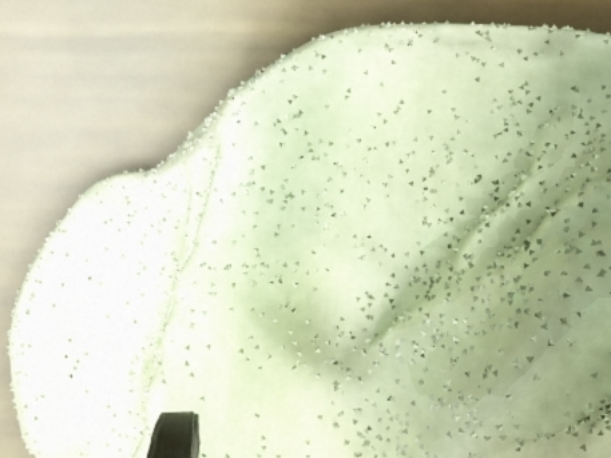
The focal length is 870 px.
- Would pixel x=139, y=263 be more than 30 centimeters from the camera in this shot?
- nope
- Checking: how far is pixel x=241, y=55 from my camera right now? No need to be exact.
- 24 centimeters
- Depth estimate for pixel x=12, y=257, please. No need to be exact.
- 25 centimeters
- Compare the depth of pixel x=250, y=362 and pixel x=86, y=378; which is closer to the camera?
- pixel x=250, y=362
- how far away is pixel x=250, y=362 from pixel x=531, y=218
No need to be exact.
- 7 centimeters
